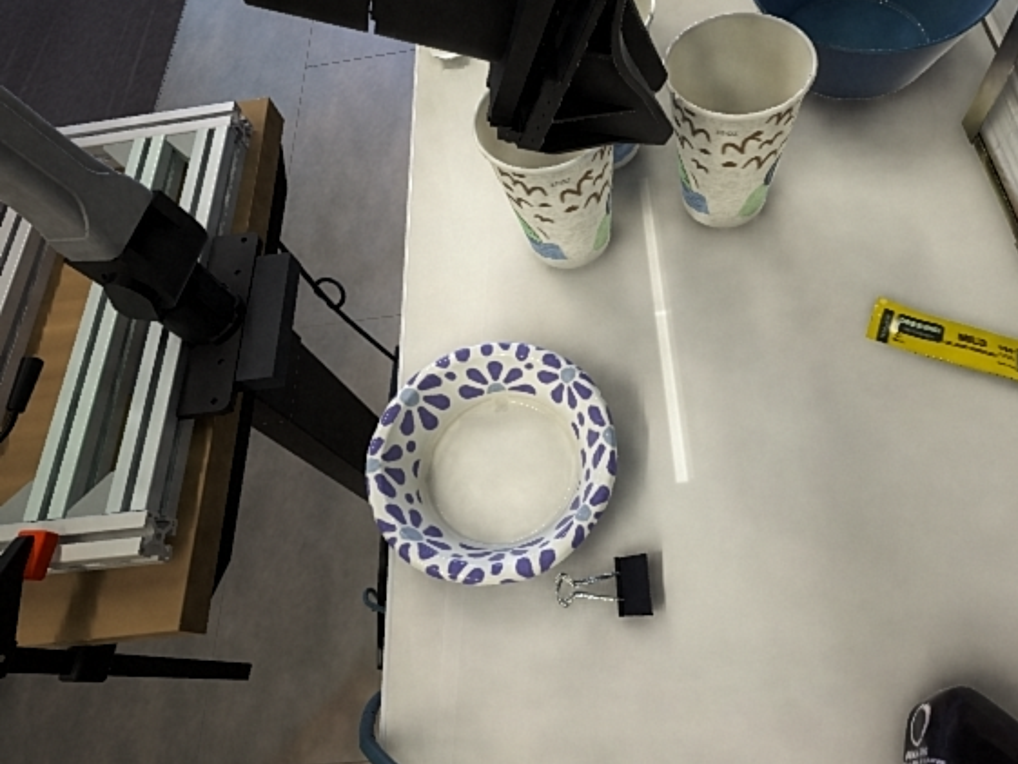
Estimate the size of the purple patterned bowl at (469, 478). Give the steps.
Physical span ≈ 14.9 cm
Opposite edges: (366, 464), (616, 464)
Span in the image = 616 − 366 = 250 px
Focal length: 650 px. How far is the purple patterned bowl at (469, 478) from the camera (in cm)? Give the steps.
Depth = focal length × physical span ÷ span in the image = 650 × 14.9 ÷ 250 = 38.7 cm
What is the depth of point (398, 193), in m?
1.690
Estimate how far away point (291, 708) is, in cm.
119.4
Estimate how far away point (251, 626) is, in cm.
126.5
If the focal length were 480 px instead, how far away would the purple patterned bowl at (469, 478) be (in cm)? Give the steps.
Depth = focal length × physical span ÷ span in the image = 480 × 14.9 ÷ 250 = 28.6 cm
